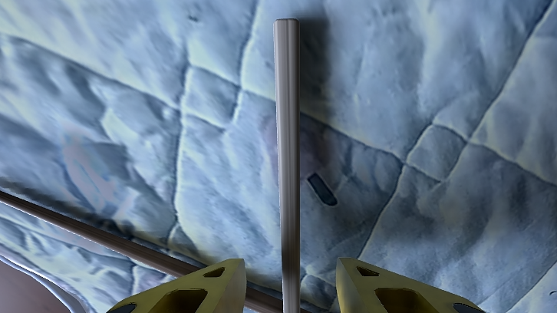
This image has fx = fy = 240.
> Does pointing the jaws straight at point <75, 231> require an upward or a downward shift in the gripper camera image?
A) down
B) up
B)
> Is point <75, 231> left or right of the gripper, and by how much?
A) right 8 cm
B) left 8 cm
B)
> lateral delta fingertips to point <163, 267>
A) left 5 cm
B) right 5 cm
A)
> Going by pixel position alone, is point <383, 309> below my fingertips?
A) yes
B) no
A)
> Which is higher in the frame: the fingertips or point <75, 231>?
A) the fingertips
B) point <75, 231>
B)
